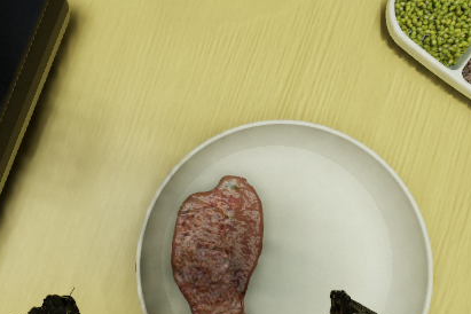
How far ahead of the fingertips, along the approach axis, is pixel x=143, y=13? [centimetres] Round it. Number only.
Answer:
21
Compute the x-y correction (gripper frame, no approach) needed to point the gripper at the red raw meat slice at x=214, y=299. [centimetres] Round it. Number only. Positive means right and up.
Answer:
[1, -8]
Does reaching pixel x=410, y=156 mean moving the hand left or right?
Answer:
right
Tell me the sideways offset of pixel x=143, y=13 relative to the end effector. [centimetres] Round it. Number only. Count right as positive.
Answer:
-6
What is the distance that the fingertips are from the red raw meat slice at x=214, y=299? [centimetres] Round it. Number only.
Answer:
13
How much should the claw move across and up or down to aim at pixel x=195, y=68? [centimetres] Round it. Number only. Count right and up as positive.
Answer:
[-1, 8]
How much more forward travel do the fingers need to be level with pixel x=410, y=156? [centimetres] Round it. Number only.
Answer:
16
